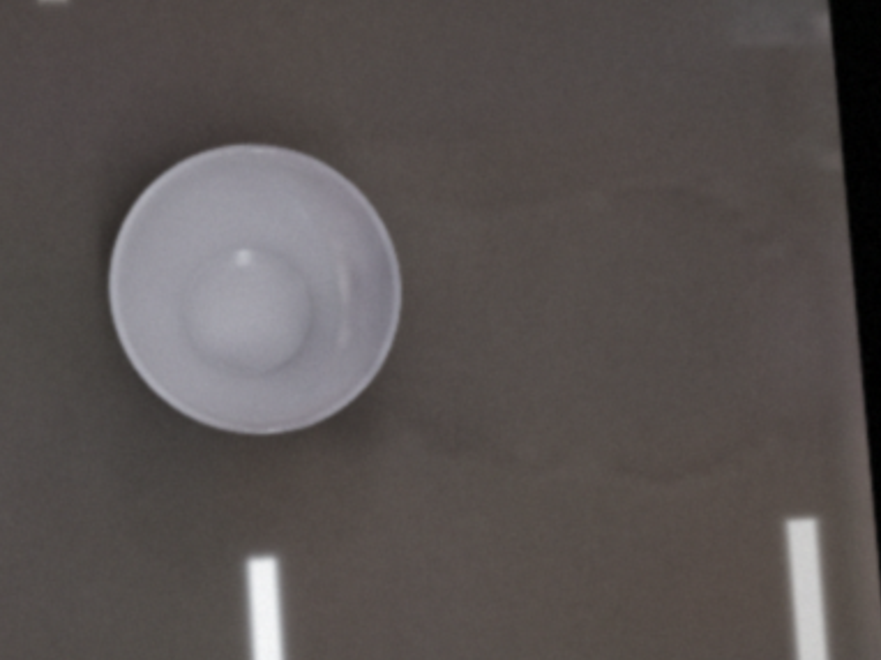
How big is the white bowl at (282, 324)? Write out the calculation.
Real size ≈ 12.9 cm
Opposite edges: (151, 184), (359, 393)
Apparent size = √((359 - 151)² + (393 - 184)²) = 295 px
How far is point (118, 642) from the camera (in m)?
0.504
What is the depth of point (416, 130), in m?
0.541
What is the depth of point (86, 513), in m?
0.504
